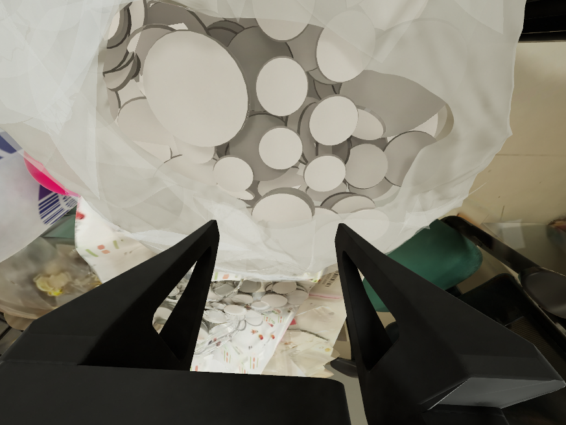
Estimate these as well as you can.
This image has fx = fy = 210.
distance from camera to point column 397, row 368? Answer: Estimated at 6.6 centimeters.
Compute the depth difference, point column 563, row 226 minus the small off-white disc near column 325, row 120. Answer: by 111.5 centimeters
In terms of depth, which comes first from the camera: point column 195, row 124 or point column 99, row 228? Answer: That's point column 195, row 124.
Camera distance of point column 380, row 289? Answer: Roughly 7.4 centimeters from the viewpoint.
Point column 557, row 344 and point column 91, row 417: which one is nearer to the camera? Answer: That's point column 91, row 417.
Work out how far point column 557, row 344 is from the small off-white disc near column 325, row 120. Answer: About 80.9 centimeters, straight-line.
